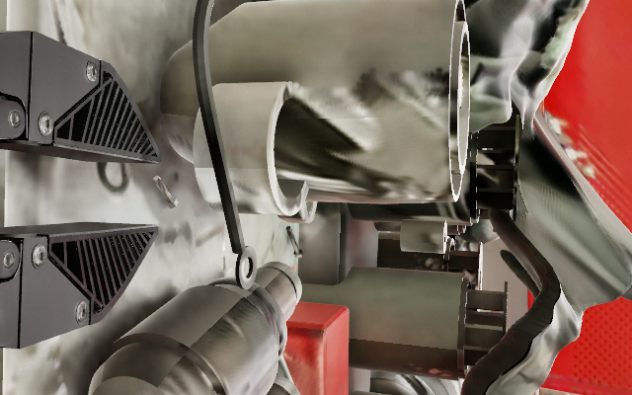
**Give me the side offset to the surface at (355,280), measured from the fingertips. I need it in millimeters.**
Maybe 62 millimeters to the right.

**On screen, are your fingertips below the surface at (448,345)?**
No.

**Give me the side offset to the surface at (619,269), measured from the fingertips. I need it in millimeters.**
Maybe 254 millimeters to the right.

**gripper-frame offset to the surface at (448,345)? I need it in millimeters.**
Move 125 millimeters to the right, 97 millimeters down and 215 millimeters forward.

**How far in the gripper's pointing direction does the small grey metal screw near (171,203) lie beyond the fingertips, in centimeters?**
Looks like 6.4 centimeters.

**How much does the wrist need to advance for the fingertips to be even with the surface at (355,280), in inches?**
9.5 inches from the fingertips.

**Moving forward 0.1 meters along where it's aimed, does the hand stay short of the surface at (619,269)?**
Yes.

